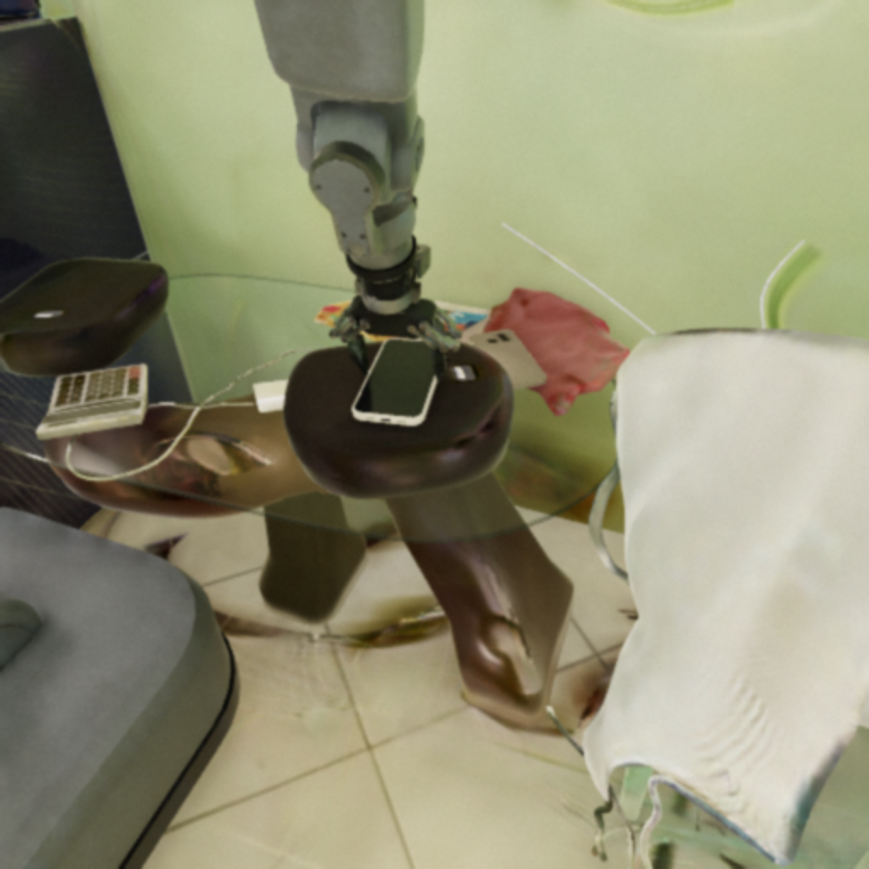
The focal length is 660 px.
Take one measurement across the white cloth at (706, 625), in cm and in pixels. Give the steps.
Actual size ≈ 36.8 cm
Opposite edges: (706, 327), (706, 812)
Apparent size = 812 - 327 = 485 px
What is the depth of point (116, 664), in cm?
80.0
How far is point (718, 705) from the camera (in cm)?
48.0
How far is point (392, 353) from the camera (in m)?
0.829
